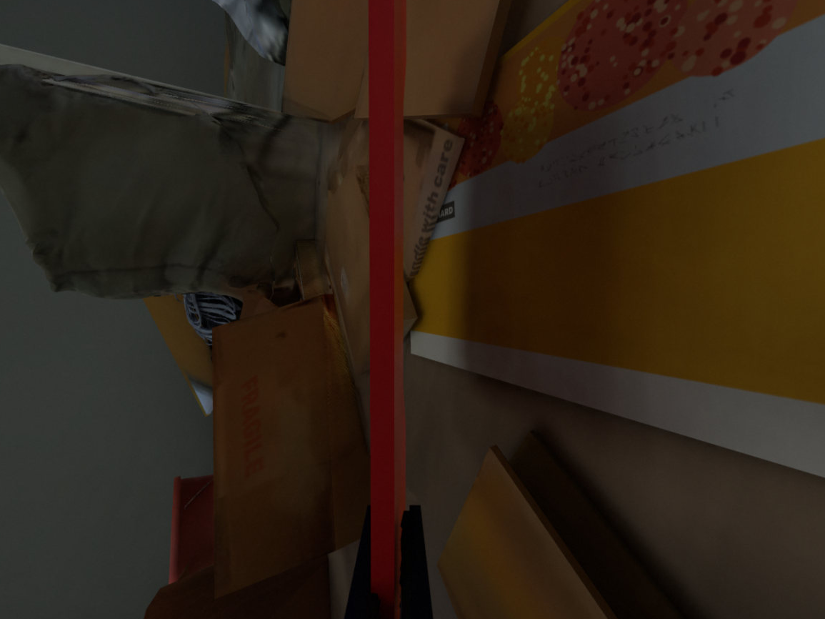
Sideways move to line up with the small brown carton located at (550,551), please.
right: 97 mm

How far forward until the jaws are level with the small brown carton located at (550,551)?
94 mm

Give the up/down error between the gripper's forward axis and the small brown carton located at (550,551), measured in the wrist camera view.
down: 98 mm

